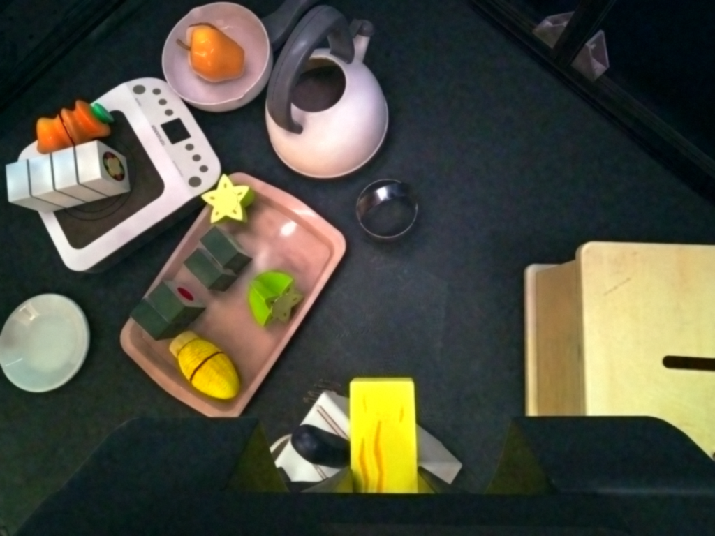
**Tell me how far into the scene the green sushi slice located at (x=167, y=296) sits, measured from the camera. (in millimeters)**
331

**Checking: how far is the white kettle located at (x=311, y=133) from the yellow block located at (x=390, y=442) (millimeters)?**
268

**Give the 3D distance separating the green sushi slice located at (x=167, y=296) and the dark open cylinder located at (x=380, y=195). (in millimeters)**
216

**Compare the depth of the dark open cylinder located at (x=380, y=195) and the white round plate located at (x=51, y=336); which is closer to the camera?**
dark open cylinder

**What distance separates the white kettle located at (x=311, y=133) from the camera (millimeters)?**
321

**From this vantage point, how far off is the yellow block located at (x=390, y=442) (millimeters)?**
136

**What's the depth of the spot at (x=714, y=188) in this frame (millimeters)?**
321

